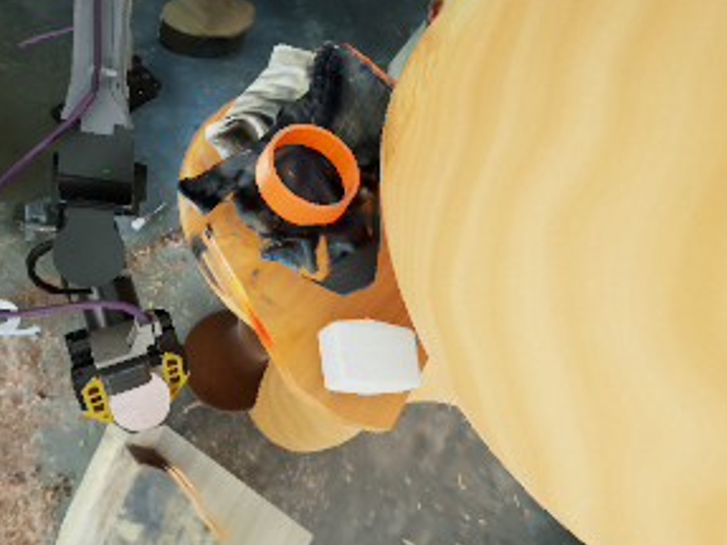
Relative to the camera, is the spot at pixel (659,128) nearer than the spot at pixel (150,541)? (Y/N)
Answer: Y
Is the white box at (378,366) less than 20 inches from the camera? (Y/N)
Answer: Y
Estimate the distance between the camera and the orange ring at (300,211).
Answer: About 11.6 inches
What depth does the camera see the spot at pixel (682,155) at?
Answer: About 8.0 inches
